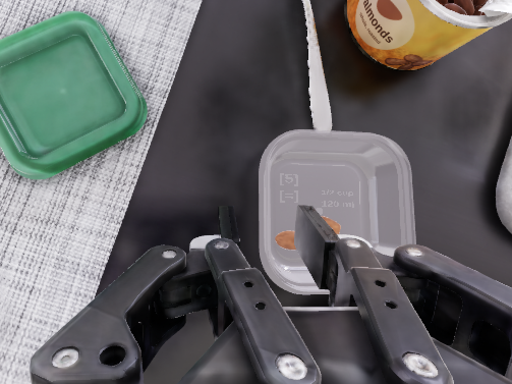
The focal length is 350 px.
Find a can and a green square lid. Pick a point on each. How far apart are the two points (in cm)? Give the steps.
Can: at (401, 16), depth ≈ 21.0 cm
Green square lid: at (45, 72), depth ≈ 21.9 cm
Gap in the image plane ≈ 21.7 cm
Depth gap = 21.9 - 21.0 = 0.9 cm
Straight-line distance = sqrt(gap in the image plane^2 + depth gap^2) = sqrt(21.7^2 + 0.9^2) = 21.7 cm
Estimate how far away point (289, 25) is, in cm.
24.9
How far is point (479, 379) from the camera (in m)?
0.075
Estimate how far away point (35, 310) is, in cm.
20.1
